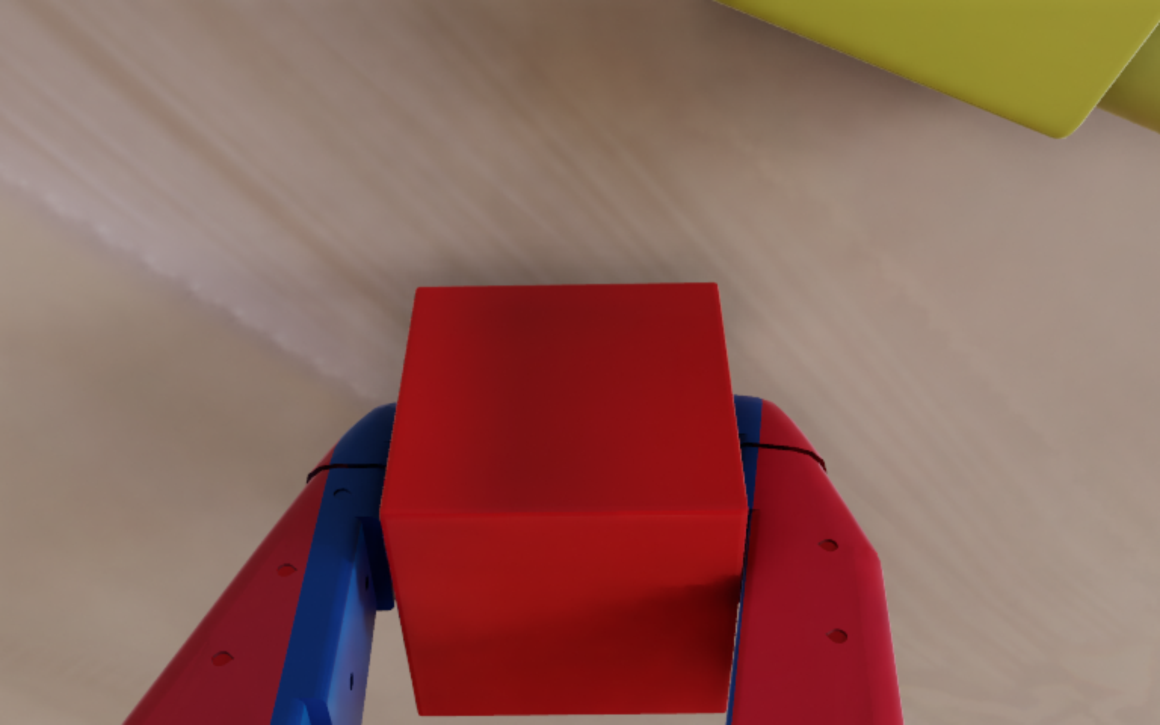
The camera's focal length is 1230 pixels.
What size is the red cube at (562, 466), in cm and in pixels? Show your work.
Physical size ≈ 4.2 cm
Opposite edges: (561, 284), (565, 714)
Size in the image = √((565 − 561)² + (714 − 284)²) = 430 px
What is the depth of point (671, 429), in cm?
10.8
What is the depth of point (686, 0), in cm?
12.3
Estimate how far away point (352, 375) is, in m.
0.156
